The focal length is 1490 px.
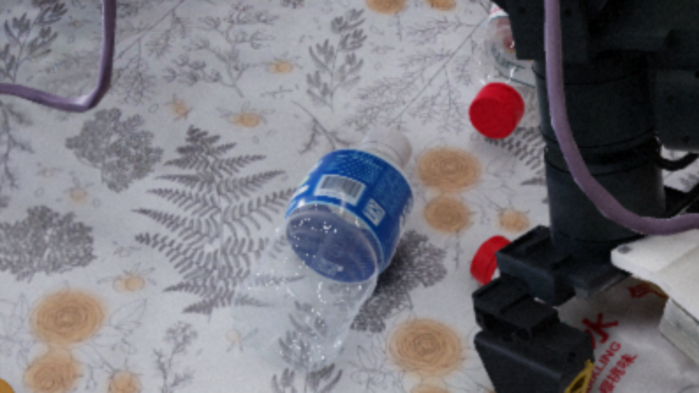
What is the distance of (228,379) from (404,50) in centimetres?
30.8

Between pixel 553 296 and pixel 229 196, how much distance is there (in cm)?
24.3

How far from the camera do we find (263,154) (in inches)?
36.16

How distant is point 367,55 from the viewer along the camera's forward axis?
3.270ft

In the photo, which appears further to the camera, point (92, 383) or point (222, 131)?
point (222, 131)

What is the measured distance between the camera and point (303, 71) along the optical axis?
3.216 feet

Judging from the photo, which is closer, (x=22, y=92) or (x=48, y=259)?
(x=22, y=92)

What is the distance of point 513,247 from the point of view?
29.64 inches

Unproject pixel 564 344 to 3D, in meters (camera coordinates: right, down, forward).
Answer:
(0.103, 0.071, 0.709)

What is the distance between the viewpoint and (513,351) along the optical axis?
2.401 feet

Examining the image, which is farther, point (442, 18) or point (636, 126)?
point (442, 18)

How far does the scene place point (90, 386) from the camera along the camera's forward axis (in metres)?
0.78

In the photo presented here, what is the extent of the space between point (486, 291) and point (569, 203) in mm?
65

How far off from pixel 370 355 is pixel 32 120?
0.905 feet

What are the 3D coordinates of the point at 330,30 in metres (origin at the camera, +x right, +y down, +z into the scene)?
(-0.013, -0.112, 1.014)

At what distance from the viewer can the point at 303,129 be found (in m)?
0.94

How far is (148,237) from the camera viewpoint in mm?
860
